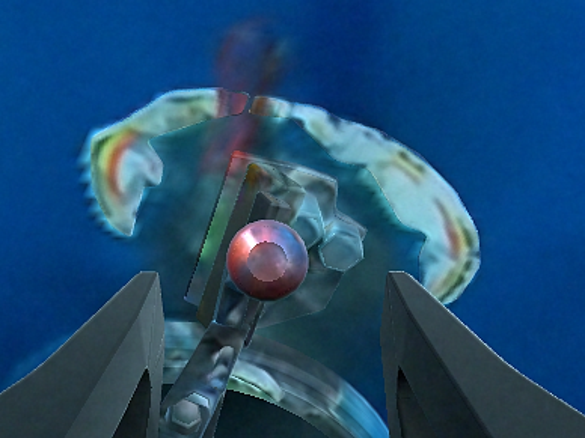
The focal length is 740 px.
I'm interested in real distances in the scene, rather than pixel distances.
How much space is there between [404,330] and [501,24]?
0.108 metres

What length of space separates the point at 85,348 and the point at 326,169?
0.129m

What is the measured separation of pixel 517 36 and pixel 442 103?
2.4cm

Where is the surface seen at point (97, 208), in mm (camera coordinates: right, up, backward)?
(-58, 3, -219)

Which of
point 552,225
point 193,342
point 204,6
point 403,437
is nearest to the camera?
point 403,437

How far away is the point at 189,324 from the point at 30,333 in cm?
5.7

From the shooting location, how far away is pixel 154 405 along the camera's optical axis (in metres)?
0.107

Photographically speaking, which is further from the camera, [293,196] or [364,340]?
[364,340]

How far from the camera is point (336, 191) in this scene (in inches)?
8.09

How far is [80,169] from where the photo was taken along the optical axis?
0.212 meters

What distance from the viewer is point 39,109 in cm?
20.3

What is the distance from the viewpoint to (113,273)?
0.231 metres

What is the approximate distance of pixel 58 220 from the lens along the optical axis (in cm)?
22.3

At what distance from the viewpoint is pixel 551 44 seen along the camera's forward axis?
180 millimetres

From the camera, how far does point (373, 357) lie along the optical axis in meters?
0.238

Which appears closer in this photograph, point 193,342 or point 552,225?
point 552,225

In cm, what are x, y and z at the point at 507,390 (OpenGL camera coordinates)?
(2.1, -1.7, -7.5)
